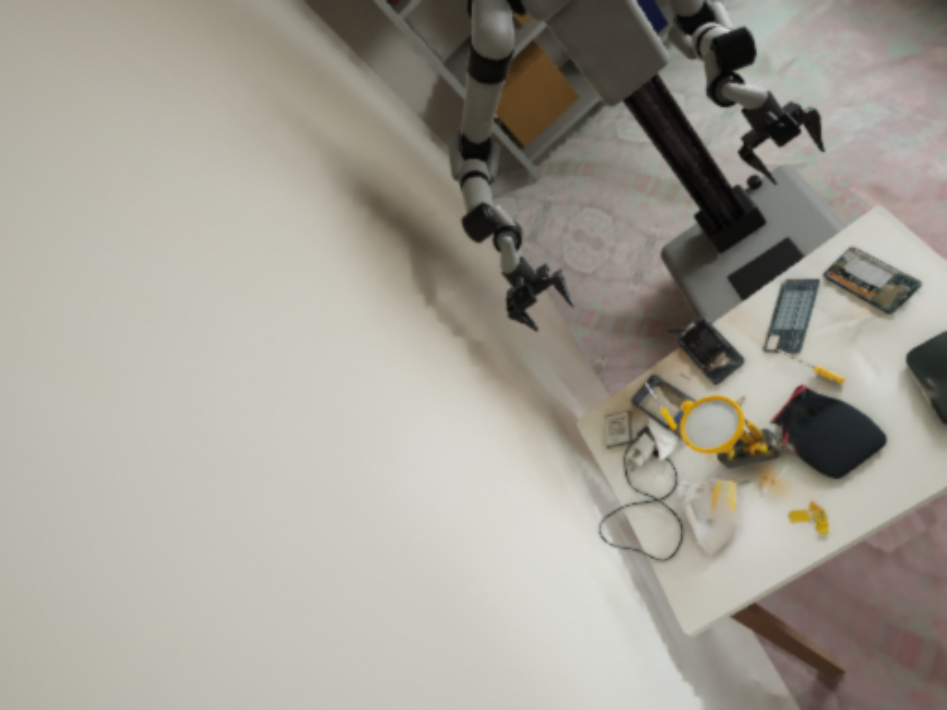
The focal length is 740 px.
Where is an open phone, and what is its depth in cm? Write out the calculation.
Pixel: (857, 272)
Edges: (861, 299), (882, 262)
Apparent size = √((882 − 861)² + (299 − 262)²) = 43 px
True size ≈ 7.8 cm
Distance = focal length × true size ÷ apparent size = 740 × 7.8 ÷ 43 = 134.2 cm
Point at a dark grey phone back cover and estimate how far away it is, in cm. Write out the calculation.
Pixel: (798, 317)
Edges: (773, 310), (810, 321)
Apparent size = √((810 − 773)² + (321 − 310)²) = 39 px
True size ≈ 7.2 cm
Distance = focal length × true size ÷ apparent size = 740 × 7.2 ÷ 39 = 136.6 cm
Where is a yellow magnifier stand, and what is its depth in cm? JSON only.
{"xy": [722, 435], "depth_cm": 111.9}
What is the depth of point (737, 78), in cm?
124.9
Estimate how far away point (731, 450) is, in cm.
127.5
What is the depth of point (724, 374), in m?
1.394
